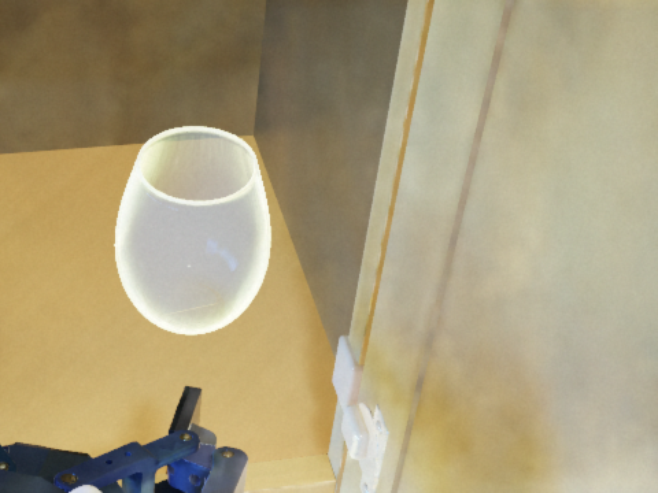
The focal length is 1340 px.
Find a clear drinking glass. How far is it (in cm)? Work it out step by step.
Pixel: (184, 256)
Edges: (193, 125), (193, 333)
Apparent size = 333 - 125 = 208 px
Actual size ≈ 11.7 cm
Depth = focal length * actual size / apparent size = 1340 * 11.7 / 208 = 75.4 cm
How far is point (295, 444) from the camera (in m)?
0.727
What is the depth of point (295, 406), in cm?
74.7
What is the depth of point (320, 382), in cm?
76.2
